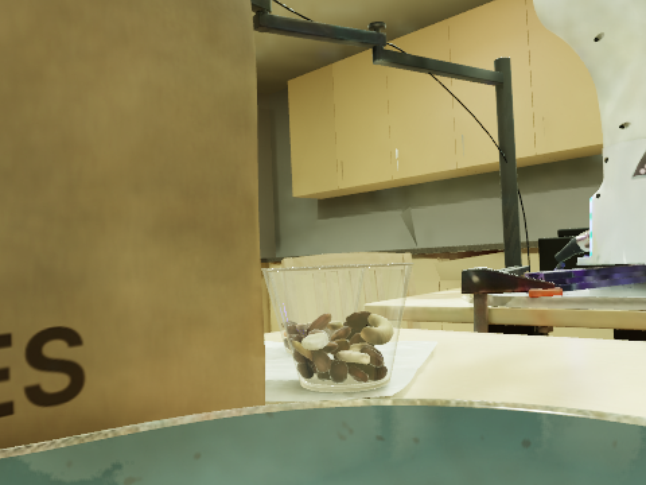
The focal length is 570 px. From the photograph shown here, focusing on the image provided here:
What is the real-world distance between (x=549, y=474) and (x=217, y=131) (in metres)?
0.15

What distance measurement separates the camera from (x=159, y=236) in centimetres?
18.8

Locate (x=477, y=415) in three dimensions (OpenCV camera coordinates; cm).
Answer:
(3.8, 4.3, 14.0)

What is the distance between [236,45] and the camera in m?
0.22

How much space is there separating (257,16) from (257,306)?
71.5 centimetres

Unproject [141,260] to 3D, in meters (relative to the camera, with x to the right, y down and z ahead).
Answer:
(-0.058, 0.006, 0.182)

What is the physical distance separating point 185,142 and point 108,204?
0.123 feet

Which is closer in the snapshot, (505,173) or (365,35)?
(365,35)

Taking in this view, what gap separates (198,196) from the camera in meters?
0.20

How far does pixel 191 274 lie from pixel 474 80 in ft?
3.25

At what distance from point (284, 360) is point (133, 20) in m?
0.28

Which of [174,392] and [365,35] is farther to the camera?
[365,35]

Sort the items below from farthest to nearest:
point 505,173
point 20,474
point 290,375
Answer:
point 505,173 > point 290,375 > point 20,474

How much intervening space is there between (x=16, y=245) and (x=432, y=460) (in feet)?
0.40

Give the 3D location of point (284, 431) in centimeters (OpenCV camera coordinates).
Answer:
(-1.0, 4.8, 14.5)

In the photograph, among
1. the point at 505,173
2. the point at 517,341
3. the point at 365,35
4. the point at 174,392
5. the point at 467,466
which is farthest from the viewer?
the point at 505,173

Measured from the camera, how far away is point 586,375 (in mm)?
336

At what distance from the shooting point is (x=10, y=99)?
0.504 ft

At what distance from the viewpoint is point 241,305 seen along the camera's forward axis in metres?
0.21

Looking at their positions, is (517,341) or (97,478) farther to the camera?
(517,341)

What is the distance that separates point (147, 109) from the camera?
0.19 metres

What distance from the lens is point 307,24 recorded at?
0.87 metres

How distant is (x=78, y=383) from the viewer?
0.16 m
